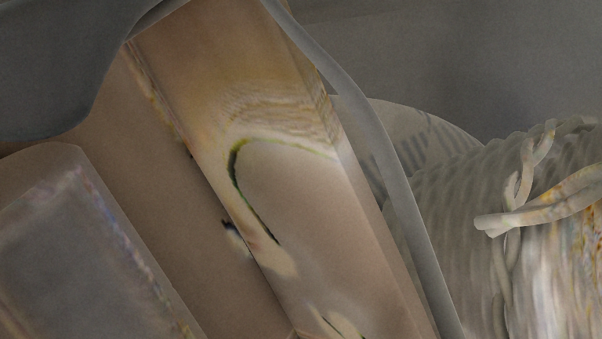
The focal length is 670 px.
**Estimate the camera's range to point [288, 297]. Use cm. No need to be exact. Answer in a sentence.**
The z-distance from the camera to point [288, 297] is 25 cm.

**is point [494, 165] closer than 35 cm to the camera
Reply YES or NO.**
YES

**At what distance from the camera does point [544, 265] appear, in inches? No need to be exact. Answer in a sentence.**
Seen from the camera, point [544, 265] lies at a depth of 9 in.

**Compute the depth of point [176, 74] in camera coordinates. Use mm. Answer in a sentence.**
The distance from the camera to point [176, 74] is 205 mm.

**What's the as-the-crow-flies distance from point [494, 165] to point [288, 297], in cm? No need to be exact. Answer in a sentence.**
Measured point to point, point [494, 165] and point [288, 297] are 9 cm apart.

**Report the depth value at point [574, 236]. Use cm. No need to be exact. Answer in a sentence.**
Point [574, 236] lies at roughly 22 cm from the camera.

